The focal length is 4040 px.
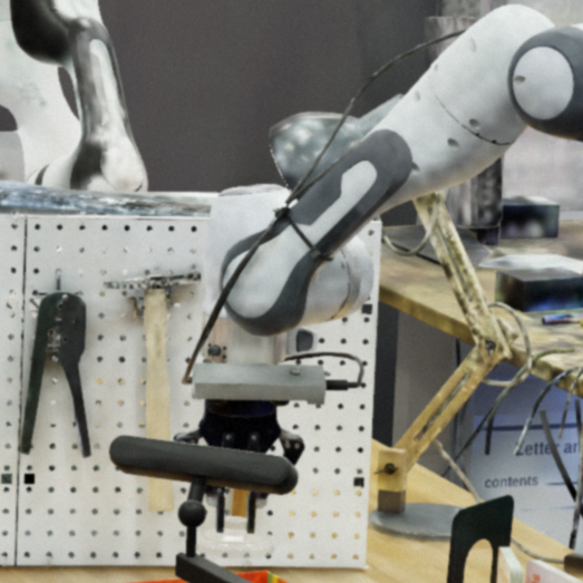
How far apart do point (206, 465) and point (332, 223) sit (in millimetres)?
379

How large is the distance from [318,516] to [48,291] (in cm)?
41.0

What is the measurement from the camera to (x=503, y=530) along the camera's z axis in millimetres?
4416

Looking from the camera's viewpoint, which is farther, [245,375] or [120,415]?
[120,415]

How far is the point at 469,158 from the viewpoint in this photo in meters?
3.91

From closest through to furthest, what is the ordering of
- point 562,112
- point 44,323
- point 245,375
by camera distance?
point 562,112 → point 245,375 → point 44,323

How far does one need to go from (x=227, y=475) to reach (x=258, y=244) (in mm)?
371

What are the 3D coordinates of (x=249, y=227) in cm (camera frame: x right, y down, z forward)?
(-4.3, -6.4, 406.7)

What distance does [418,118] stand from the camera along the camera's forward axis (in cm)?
390.5

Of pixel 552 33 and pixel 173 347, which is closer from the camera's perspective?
pixel 552 33

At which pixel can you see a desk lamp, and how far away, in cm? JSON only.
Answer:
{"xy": [443, 231], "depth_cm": 480.3}

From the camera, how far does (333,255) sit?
12.949 feet

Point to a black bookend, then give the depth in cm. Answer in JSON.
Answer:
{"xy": [468, 528], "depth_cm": 435.8}

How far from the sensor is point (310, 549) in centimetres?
464.9

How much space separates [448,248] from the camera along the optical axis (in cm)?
480.9

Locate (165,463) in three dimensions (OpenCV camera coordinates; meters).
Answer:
(-0.114, 0.155, 3.650)

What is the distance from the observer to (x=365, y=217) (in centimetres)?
391.6

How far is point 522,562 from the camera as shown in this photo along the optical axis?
4727 millimetres

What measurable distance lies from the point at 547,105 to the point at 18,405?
40.36 inches
